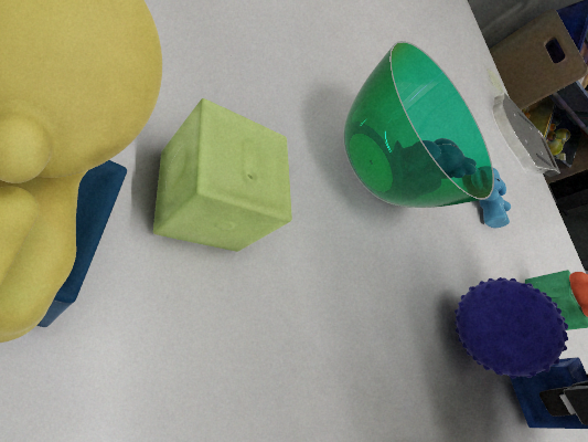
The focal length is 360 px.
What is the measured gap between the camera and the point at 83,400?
0.474ft

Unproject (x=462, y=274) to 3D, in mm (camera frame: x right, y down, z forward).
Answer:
(189, 60, 415)

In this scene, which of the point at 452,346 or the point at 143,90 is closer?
the point at 143,90

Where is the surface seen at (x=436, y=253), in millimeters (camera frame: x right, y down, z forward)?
(151, 35, 392)

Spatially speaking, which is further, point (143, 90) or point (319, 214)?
point (319, 214)

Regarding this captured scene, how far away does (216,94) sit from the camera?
0.26m

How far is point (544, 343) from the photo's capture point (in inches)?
11.58

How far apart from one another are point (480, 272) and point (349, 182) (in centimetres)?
23.1

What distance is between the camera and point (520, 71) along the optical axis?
50.71 inches

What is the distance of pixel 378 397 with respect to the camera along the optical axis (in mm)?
258

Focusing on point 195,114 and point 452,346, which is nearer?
point 195,114

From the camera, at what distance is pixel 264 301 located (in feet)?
0.73

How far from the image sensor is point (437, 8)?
2.666 ft

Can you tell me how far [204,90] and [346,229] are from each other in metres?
0.16

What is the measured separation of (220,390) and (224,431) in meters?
0.02

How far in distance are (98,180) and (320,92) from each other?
0.27 m

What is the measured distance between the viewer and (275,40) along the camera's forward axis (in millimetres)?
338
